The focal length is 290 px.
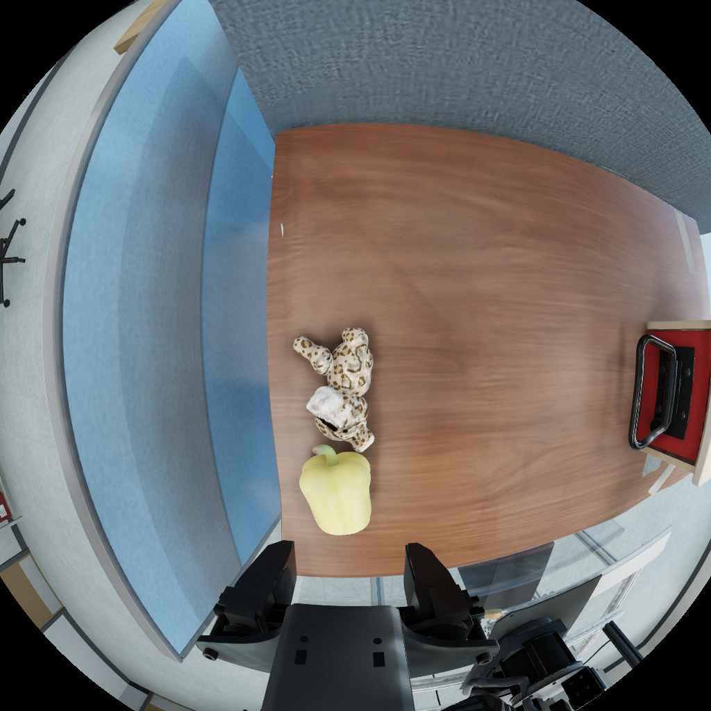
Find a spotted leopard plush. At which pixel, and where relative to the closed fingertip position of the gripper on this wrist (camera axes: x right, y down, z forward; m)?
(333, 407), offset (-0.010, -0.067, 0.049)

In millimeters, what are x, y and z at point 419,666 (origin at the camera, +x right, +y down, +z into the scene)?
(20, 97, 50)

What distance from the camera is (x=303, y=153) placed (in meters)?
0.187

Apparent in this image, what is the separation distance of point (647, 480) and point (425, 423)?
1.082 feet

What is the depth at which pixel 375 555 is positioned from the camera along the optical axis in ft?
0.675

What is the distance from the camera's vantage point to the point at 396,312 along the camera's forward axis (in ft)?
0.636

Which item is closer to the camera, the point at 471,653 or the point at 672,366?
the point at 471,653

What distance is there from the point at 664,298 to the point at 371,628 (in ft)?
1.310

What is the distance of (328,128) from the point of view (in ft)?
0.609

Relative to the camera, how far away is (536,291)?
19.1cm

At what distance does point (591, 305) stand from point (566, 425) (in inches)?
4.24

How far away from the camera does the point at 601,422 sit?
0.197 meters

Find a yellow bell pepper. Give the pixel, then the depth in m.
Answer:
(324, 475), 0.162 m

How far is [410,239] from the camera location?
19.1cm

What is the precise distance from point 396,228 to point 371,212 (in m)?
0.022

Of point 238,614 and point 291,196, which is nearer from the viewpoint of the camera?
point 238,614

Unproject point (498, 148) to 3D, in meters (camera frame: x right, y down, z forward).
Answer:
(0.125, -0.180, 0.184)

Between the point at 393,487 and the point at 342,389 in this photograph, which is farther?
the point at 393,487

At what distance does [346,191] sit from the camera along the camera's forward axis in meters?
0.189
